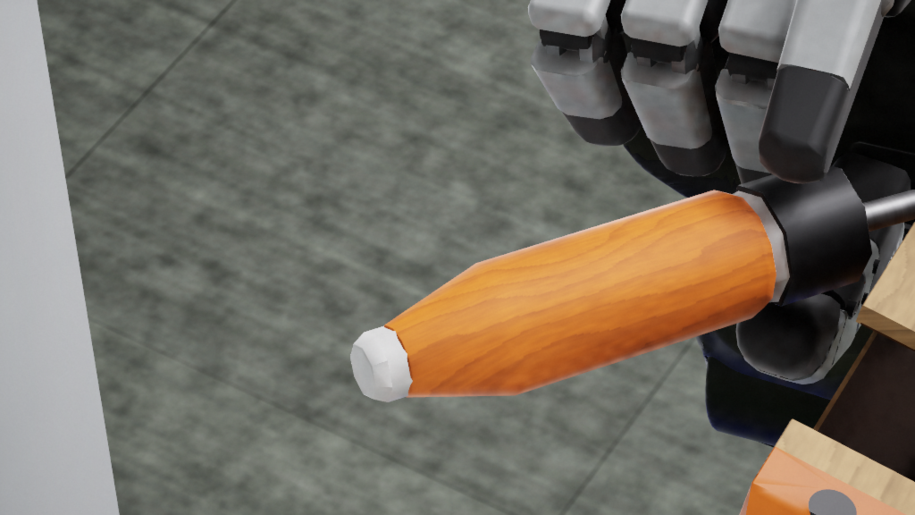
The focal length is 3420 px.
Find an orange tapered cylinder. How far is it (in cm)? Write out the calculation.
Position in the image: (523, 332)
Edge pixels: (354, 372), (866, 214)
Apparent size = √((866 − 354)² + (372 − 214)²) = 536 px
Physical size ≈ 11.1 cm
Distance from the camera = focal length × physical size ÷ apparent size = 3420 × 11.1 ÷ 536 = 70.8 cm
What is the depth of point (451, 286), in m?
0.66
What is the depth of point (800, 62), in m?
0.68
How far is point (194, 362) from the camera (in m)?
2.53
